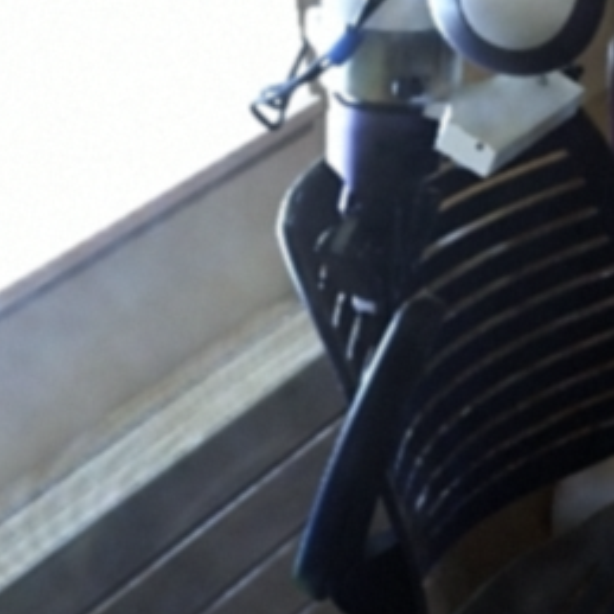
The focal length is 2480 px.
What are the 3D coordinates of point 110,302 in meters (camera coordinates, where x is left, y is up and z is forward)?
(0.176, 0.004, 2.215)

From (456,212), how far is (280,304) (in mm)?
459

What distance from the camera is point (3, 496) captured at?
6.840 feet

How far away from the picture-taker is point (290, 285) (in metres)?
2.450

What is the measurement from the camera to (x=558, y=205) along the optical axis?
2.029 metres

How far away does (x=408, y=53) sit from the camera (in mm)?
1512

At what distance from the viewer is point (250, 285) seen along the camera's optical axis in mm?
2392

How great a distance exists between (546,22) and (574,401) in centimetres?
71.2

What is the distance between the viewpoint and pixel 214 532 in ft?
7.066

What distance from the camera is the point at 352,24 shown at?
1477mm

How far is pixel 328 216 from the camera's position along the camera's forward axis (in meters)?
1.848

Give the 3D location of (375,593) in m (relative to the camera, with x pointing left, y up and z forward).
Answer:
(-0.048, -0.198, 1.706)

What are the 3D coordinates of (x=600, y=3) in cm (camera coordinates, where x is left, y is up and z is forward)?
(-16.4, 16.9, 140.2)

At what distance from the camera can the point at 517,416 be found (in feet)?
6.640

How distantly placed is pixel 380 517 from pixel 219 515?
0.265 metres
